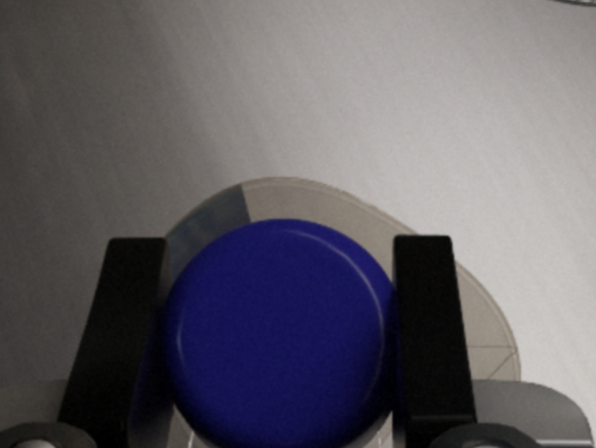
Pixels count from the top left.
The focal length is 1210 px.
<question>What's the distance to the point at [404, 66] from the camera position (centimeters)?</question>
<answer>43.7 centimeters</answer>
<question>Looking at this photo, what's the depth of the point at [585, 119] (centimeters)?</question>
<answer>42.4 centimeters</answer>
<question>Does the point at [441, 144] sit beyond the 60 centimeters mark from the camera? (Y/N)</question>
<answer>N</answer>
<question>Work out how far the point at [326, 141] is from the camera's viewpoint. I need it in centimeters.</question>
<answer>42.4 centimeters</answer>
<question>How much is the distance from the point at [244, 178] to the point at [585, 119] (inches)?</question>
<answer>4.8 inches</answer>
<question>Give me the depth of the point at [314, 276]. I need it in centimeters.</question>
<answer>14.0 centimeters</answer>
